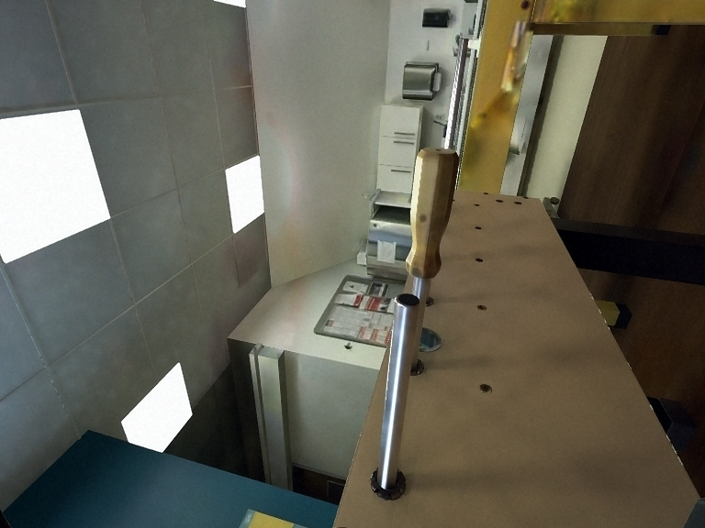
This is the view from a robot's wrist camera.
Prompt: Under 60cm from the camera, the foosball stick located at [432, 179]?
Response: yes

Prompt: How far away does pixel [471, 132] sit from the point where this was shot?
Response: 146.0cm

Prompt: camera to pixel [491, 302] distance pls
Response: 58.9cm

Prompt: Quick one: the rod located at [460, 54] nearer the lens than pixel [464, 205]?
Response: yes

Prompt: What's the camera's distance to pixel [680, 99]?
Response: 147.7cm

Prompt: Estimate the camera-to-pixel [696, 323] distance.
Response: 120.5cm

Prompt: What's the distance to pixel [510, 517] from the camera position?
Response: 30.7cm

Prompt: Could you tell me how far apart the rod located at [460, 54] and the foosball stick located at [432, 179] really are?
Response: 47.2cm

